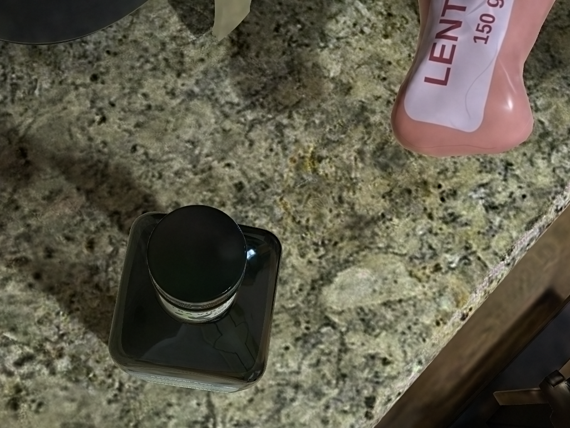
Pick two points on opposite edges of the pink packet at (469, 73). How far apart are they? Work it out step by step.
True span ≈ 5.6 cm
Edges: (412, 63), (523, 83)
Span in pixels = √((523 − 412)² + (83 − 63)²) = 113 px
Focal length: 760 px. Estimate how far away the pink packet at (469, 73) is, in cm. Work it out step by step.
Distance from the camera = focal length × true span / span in pixels = 760 × 5.6 / 113 = 37.7 cm
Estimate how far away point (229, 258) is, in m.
0.24
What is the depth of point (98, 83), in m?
0.57
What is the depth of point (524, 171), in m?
0.59
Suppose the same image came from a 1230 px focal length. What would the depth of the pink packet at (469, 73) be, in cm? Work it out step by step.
Distance from the camera = focal length × true span / span in pixels = 1230 × 5.6 / 113 = 61.0 cm
